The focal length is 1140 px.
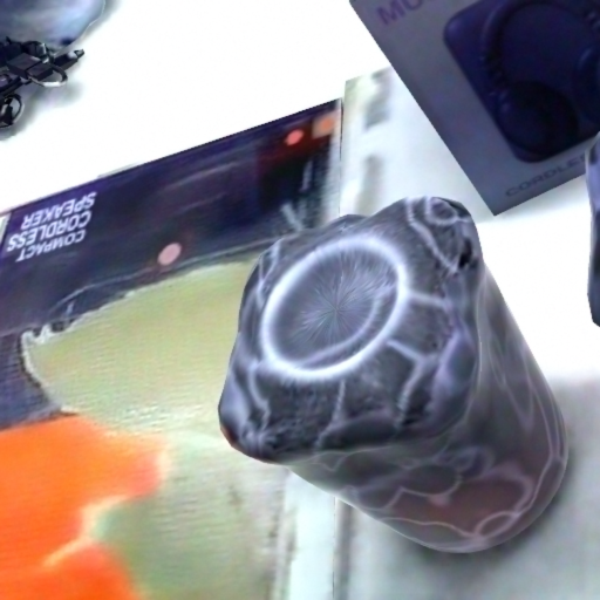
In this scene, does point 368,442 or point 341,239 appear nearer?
point 368,442

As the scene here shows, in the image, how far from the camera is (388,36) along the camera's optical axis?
15.50 inches

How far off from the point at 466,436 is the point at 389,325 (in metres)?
0.04

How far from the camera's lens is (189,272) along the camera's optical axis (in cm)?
54.9

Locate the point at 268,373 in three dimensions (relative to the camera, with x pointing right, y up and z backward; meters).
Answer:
(-0.009, -0.021, -0.330)

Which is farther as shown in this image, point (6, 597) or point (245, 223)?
point (245, 223)

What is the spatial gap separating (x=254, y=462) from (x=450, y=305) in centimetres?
17.0

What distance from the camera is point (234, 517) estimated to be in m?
0.45

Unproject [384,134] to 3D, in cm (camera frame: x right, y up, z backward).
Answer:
(4.0, 7.7, -52.9)

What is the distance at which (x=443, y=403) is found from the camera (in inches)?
11.84

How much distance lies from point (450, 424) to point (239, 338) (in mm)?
78

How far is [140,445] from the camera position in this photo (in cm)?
49.8

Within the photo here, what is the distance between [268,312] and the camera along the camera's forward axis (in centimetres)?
34.4

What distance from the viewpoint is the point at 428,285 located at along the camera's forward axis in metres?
0.32

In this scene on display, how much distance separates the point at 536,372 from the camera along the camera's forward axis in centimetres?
36.7

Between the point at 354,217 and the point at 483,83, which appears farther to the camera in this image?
the point at 483,83

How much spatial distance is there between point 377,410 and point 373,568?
0.377 feet

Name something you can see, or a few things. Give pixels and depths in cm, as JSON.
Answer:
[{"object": "speaker", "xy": [415, 348], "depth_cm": 30.8}]
